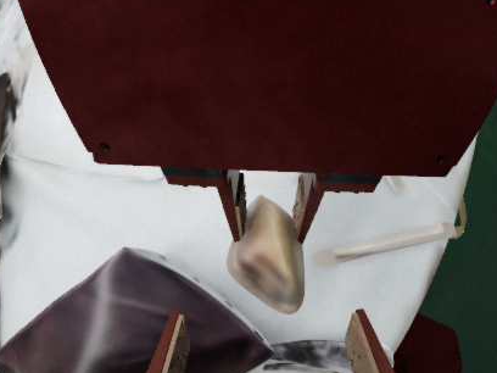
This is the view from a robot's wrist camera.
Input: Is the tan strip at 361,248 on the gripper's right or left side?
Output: right
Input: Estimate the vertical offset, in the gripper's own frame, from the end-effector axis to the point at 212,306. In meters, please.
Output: down by 0.095 m
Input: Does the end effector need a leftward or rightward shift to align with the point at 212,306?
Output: left
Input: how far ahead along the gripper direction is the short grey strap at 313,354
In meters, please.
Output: 0.105 m
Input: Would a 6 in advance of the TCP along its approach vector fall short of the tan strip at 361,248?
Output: yes
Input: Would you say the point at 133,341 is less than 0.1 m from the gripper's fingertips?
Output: no
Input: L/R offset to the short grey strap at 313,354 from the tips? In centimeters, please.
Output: right by 5.7 cm
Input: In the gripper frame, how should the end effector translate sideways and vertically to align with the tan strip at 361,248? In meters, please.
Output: right by 0.128 m, down by 0.094 m
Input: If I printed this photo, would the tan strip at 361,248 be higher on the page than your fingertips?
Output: yes
